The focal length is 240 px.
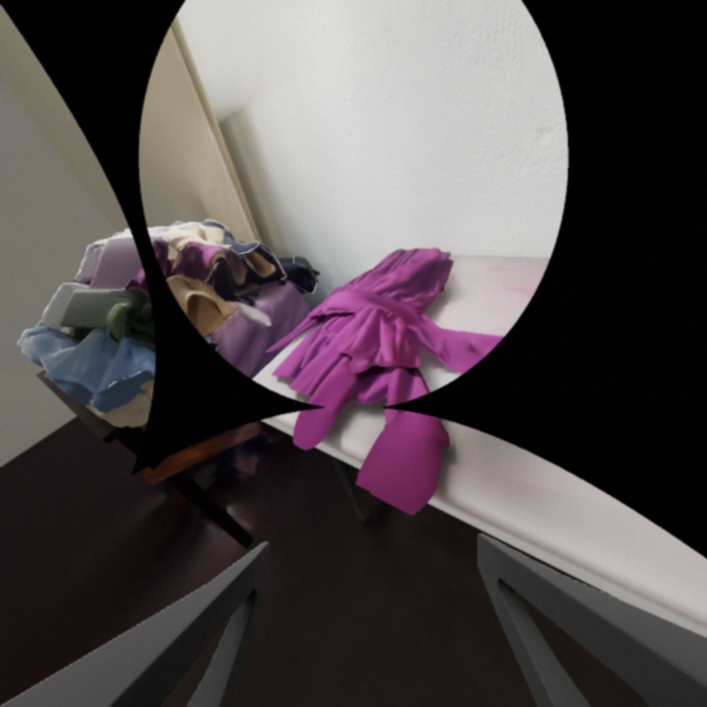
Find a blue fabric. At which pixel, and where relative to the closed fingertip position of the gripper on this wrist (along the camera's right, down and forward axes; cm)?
[132,367], offset (-32.8, -6.6, 23.9)

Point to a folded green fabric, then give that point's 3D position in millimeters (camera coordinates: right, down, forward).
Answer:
(95, 305), at (-378, -70, 347)

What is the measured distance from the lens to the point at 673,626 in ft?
0.16

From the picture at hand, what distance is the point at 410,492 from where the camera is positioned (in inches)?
8.14

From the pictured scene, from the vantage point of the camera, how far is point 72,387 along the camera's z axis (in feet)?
1.11

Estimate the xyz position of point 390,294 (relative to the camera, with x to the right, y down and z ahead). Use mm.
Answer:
(69, -110, 441)

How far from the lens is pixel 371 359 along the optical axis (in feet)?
1.02

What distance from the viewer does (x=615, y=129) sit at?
0.01 m

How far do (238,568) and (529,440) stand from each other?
10.5cm

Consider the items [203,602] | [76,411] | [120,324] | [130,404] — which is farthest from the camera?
[76,411]

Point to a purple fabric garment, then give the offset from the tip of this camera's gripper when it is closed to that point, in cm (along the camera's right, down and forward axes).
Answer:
[323, 384], offset (-4.9, -4.5, 20.9)

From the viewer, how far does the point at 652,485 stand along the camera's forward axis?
0.039 ft

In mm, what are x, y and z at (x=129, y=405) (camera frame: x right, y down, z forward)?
(-339, 80, 359)

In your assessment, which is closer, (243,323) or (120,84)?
(120,84)

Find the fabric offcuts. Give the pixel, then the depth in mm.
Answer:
(203, 264), 438 mm

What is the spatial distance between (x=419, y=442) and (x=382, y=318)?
20.0 cm

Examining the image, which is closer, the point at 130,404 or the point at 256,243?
the point at 130,404

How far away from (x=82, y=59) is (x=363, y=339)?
12.95 inches

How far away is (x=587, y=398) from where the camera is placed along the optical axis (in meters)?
0.02

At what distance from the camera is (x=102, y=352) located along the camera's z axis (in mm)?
348

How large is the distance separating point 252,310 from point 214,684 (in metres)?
0.54
